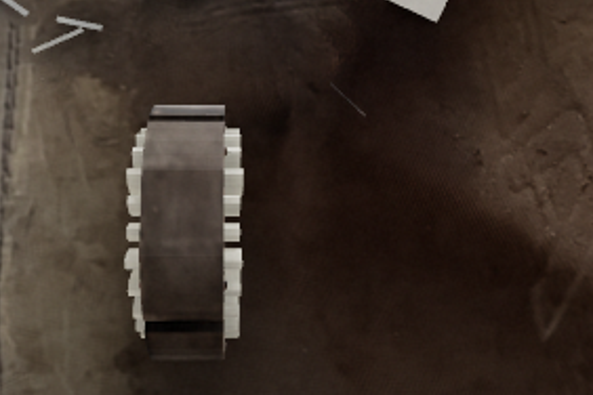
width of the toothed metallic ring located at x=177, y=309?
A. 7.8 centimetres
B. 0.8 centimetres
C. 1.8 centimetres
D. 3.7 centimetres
D
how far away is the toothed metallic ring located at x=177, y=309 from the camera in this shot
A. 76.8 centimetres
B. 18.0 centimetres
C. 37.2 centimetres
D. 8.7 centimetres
B
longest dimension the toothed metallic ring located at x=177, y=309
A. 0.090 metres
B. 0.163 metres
A
